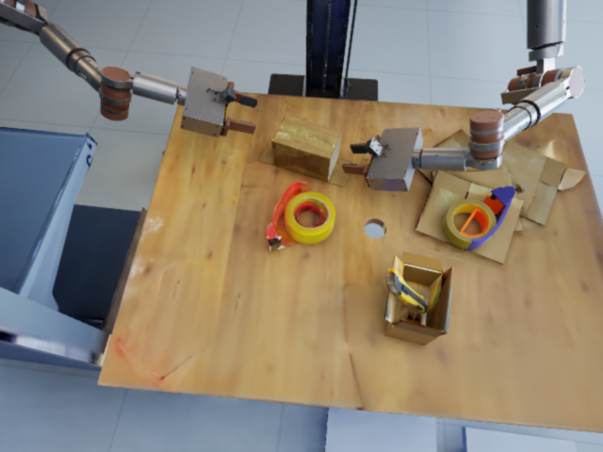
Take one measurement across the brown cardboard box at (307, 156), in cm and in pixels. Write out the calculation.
Physical size ≈ 12.4 cm
Opposite edges: (302, 174), (318, 124)
Apparent size = √((318 − 302)² + (174 − 124)²) = 52 px
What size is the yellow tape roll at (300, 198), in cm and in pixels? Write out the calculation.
Physical size ≈ 12.1 cm
Opposite edges: (309, 191), (309, 243)
Apparent size = 243 − 191 = 52 px
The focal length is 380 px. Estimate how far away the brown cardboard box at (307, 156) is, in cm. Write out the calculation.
Depth = focal length × physical size / apparent size = 380 × 12.4 / 52 = 90.6 cm
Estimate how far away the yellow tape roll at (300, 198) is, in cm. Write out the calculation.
Depth = focal length × physical size / apparent size = 380 × 12.1 / 52 = 88.4 cm
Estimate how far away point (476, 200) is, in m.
0.839
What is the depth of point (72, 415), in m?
1.424
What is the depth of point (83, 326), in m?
0.701
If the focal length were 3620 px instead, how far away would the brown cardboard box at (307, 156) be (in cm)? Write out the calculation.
Depth = focal length × physical size / apparent size = 3620 × 12.4 / 52 = 863.2 cm
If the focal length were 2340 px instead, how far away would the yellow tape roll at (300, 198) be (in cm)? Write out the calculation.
Depth = focal length × physical size / apparent size = 2340 × 12.1 / 52 = 544.5 cm
